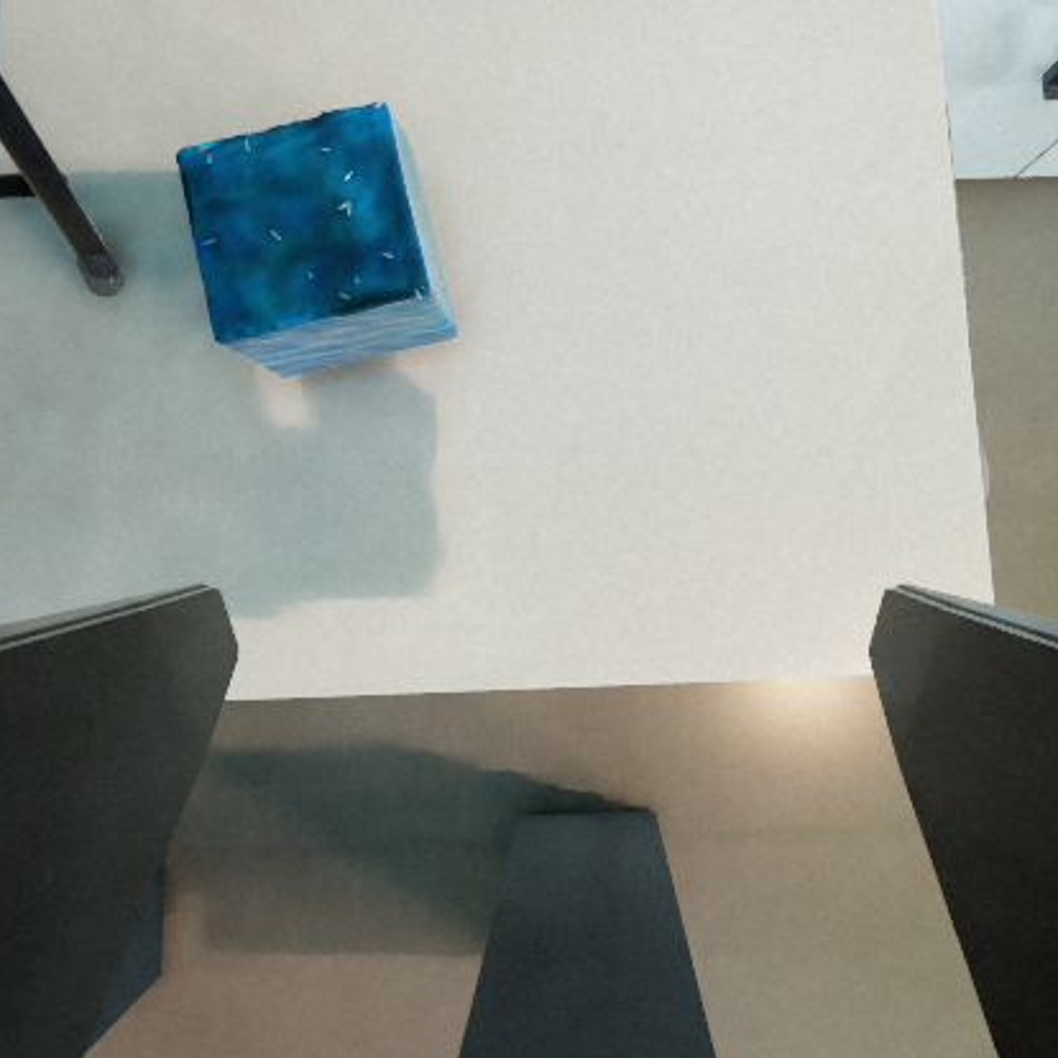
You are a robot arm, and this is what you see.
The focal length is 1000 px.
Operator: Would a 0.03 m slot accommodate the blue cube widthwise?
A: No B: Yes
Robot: A
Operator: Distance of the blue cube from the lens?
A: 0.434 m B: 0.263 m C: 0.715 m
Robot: B
